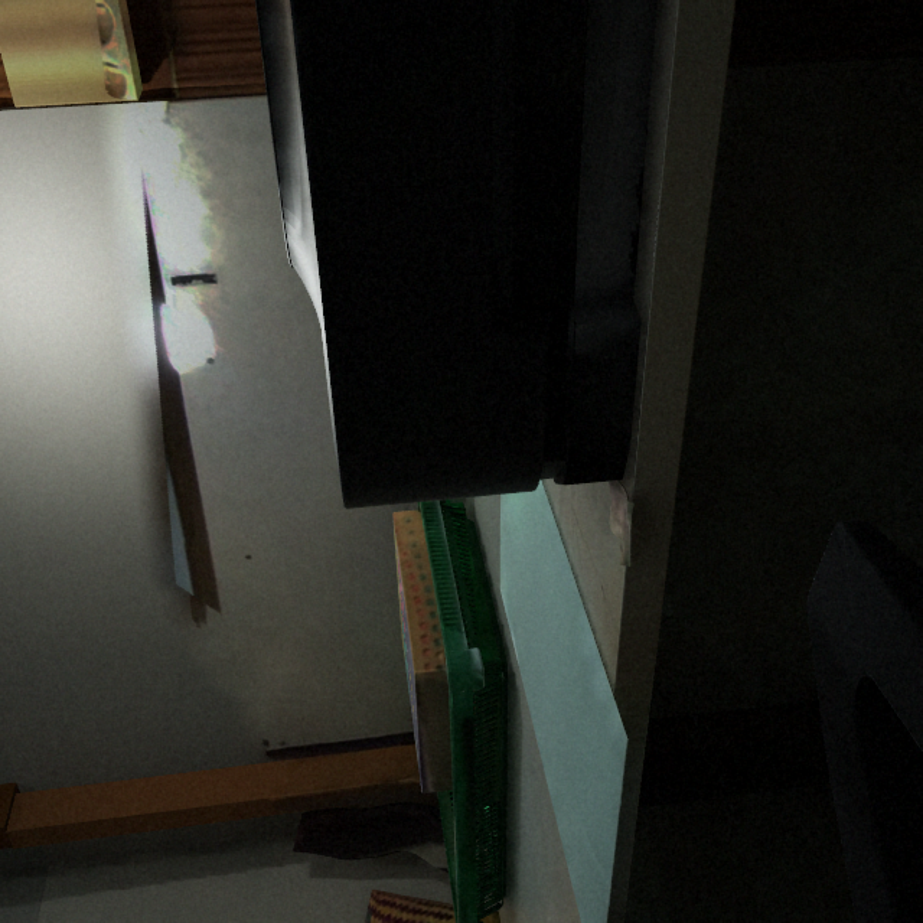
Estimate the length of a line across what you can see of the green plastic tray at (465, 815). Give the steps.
Physical size ≈ 39.2 cm
Edge pixels: (456, 506), (485, 916)
Size in pixels = √((485 - 456)² + (916 - 506)²) = 411 px
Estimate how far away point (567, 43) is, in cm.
32.3
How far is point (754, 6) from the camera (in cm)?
83.4
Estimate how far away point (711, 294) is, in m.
0.963
